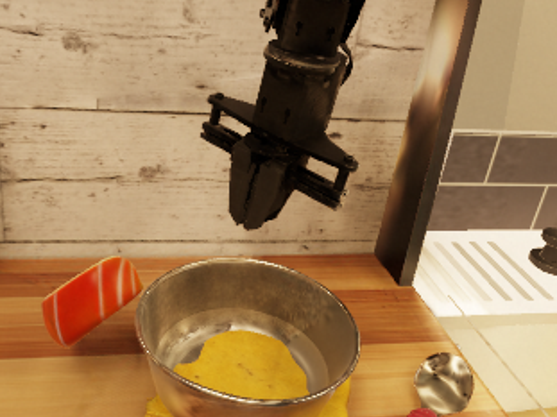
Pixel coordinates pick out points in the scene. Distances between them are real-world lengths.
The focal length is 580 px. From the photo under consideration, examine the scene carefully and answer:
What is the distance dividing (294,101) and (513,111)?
1.065 m

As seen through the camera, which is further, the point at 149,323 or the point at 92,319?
the point at 149,323

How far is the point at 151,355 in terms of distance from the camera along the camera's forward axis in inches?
11.08

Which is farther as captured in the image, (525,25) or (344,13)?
(525,25)

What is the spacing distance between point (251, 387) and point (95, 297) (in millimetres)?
103

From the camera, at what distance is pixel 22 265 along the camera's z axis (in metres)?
0.419

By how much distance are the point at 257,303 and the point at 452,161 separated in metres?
0.247

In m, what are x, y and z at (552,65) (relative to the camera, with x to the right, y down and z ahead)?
(0.544, -0.288, 1.220)

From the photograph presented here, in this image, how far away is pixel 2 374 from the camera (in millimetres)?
327

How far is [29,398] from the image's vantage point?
1.037 ft

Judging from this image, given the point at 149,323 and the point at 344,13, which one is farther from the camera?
the point at 149,323

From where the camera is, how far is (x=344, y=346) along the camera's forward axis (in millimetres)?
327

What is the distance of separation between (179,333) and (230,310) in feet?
0.119

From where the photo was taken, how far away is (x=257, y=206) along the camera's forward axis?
1.122ft

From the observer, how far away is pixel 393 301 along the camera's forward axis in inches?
17.72

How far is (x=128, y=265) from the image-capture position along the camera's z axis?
307 mm

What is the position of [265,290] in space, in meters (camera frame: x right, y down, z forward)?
(-0.009, 0.052, 0.371)
